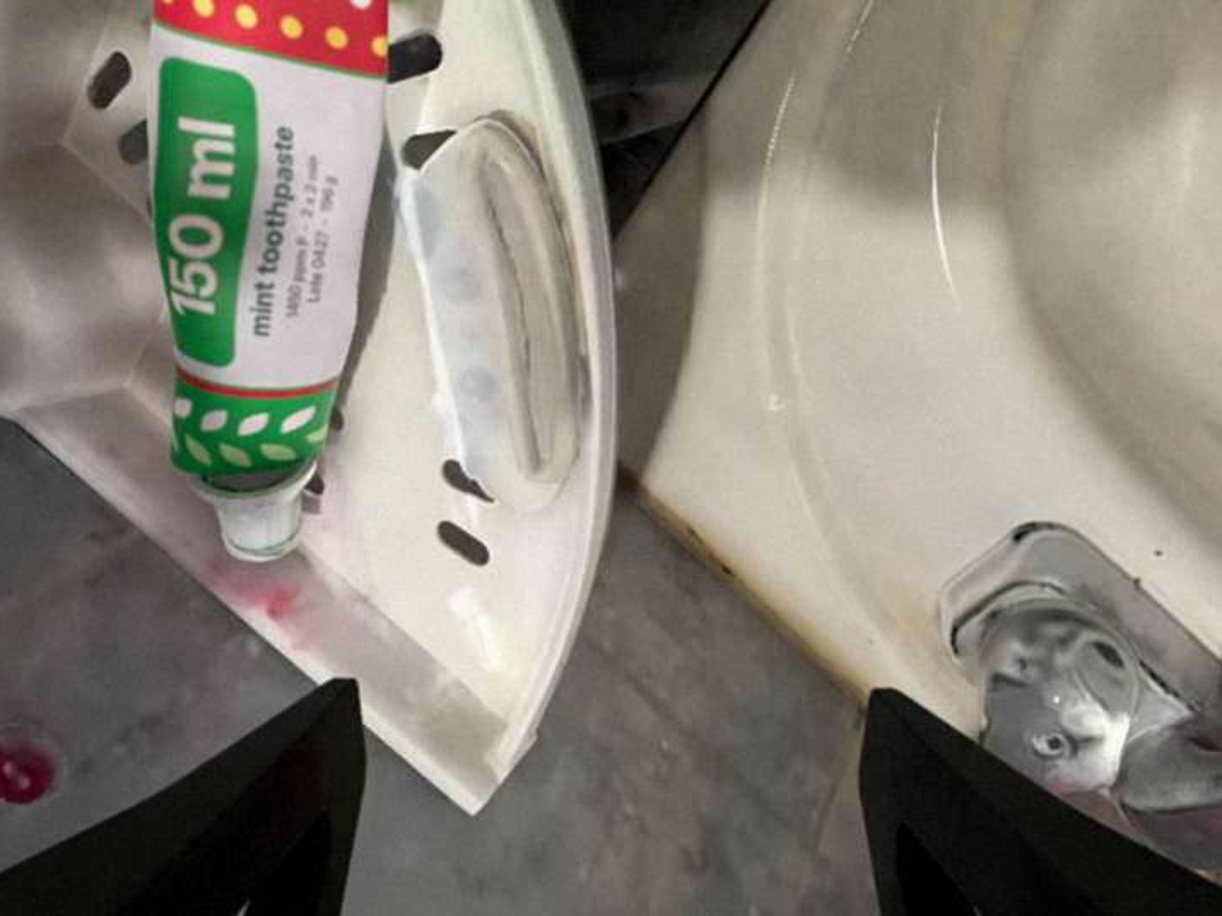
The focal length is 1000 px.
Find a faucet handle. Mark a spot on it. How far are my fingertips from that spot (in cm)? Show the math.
Where the fingertips would meet: at (612, 727), depth: about 11.5 cm
Faucet handle: at (1067, 662), depth: about 28.4 cm
Ahead = object depth - fingertip depth = 28.4 - 11.5 = 16.9 cm
Right of the fingertips: about 13.2 cm
Down from the fingertips: about 3.3 cm
Straight-line distance = sqrt(ahead^2 + right^2 + down^2) = sqrt(16.9^2 + 13.2^2 + 3.3^2) = 21.7 cm
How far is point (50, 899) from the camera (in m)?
0.063
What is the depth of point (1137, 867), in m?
0.070
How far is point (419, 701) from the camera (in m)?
0.257
